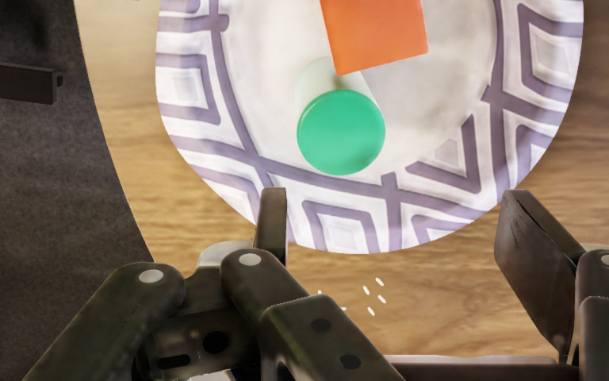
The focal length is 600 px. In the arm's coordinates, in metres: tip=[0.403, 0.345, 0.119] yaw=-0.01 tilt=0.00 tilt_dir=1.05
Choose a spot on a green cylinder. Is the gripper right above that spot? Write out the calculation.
Green cylinder: at (346, 110)
Spot straight below the gripper: (354, 119)
Offset right in the image ≈ -0.010 m
Offset up in the image ≈ 0.020 m
Image right, in the arm's axes = (cos(yaw), sin(yaw)) = (cos(-0.01), sin(-0.01)) = (1.000, -0.010)
Image up, in the arm's axes = (-sin(yaw), cos(yaw)) = (0.010, 1.000)
Move = offset right × image right + offset up × image up = -0.010 × (1.000, -0.010) + 0.020 × (0.010, 1.000) = (-0.010, 0.020) m
Target = tip + move = (0.403, 0.345) + (-0.010, 0.020) = (0.393, 0.365) m
Distance to move = √((-0.010)² + 0.020²) = 0.022 m
Lined up (within 0.02 m)? 0.022 ≥ 0.02, so no
